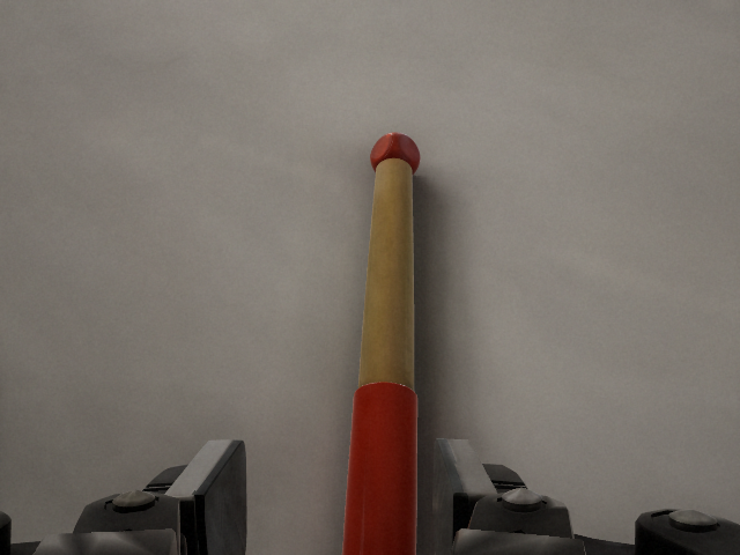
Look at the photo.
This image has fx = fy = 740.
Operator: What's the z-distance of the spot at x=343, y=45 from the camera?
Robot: 26.9 cm
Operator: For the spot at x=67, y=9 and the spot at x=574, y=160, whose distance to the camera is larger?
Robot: the spot at x=67, y=9
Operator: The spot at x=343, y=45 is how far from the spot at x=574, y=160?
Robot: 9.5 cm
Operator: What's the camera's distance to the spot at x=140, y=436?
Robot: 18.3 cm
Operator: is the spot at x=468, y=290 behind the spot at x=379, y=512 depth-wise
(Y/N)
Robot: Y
